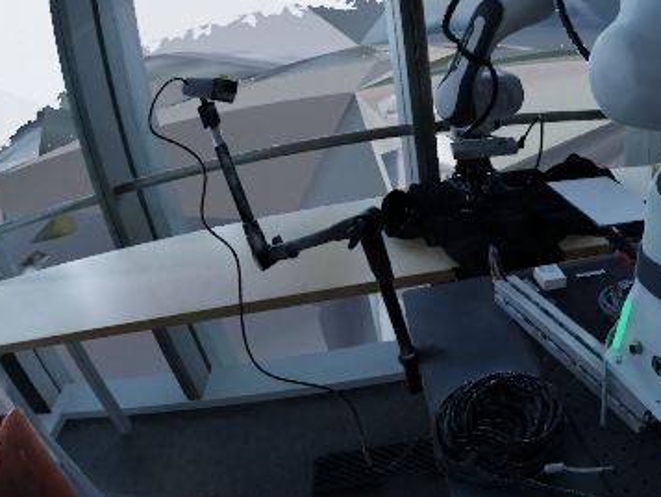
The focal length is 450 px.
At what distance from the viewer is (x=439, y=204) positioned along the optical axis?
102.3 cm

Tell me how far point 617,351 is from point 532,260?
0.382m

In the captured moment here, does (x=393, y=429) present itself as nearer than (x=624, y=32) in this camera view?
No

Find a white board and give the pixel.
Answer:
(602, 197)

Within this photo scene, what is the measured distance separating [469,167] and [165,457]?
1.439m

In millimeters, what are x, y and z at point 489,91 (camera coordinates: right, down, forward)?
(277, -288, 739)

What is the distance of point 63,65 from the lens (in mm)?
1137

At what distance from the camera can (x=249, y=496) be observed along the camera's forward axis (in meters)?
1.275

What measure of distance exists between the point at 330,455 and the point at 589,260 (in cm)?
103.2

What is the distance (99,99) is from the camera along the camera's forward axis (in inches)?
49.79

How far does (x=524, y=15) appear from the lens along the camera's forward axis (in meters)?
0.602

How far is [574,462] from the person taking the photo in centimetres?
39.9

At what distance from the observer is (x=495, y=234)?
2.864 feet

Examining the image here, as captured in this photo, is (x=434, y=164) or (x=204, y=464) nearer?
(x=434, y=164)

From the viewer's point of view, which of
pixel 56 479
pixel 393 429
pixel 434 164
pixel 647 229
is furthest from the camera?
pixel 393 429

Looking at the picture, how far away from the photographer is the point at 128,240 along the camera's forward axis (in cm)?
138.5

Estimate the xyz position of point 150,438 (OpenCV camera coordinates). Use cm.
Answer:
(-74.5, 72.5, 158.8)

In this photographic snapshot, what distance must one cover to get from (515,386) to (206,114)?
0.552 meters

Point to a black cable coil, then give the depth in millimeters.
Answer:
[543, 405], 464 millimeters
